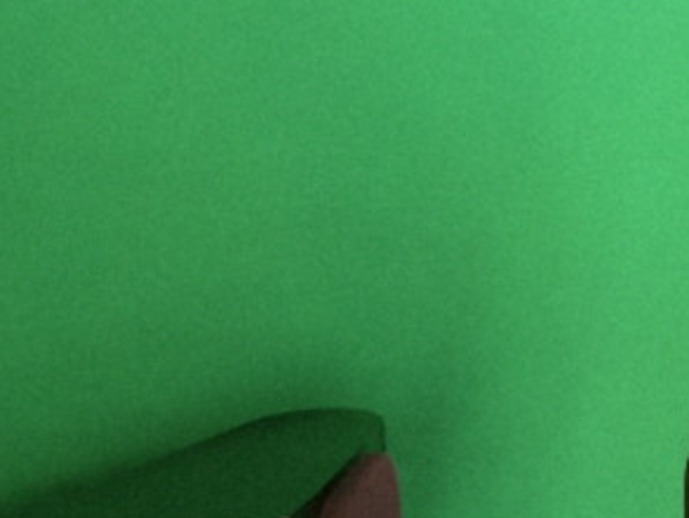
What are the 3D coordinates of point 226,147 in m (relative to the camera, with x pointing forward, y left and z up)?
(0.116, 0.015, 0.015)

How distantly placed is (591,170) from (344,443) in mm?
106

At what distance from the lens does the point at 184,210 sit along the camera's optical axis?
11.2cm

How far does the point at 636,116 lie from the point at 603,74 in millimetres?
18

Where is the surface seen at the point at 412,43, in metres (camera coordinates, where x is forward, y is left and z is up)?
(0.140, -0.012, 0.037)

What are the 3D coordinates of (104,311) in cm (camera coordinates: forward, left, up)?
(10.6, 2.9, -0.7)

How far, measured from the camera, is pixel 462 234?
15.0cm

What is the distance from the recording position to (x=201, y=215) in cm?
11.4

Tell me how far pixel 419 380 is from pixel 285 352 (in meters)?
0.031

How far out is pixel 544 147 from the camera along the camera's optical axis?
167 millimetres

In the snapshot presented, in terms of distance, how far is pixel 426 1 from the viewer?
142mm

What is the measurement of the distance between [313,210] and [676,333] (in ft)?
0.434

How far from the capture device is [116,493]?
9.1 centimetres

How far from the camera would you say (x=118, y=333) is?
107 millimetres

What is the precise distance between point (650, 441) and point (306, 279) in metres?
0.128

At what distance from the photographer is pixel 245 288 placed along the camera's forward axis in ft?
0.390

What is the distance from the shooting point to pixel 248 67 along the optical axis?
11.8 centimetres
